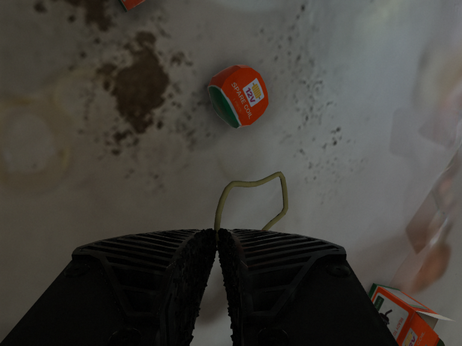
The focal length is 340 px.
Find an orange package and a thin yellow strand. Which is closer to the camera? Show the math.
Orange package: pixel (236, 106), depth: about 19.6 cm
Thin yellow strand: pixel (222, 201), depth: about 11.9 cm
Compare the depths: 11.9 < 19.6
Closer to the camera: thin yellow strand
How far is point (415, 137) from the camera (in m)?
0.321
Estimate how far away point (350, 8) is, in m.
0.248
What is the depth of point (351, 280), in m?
0.069
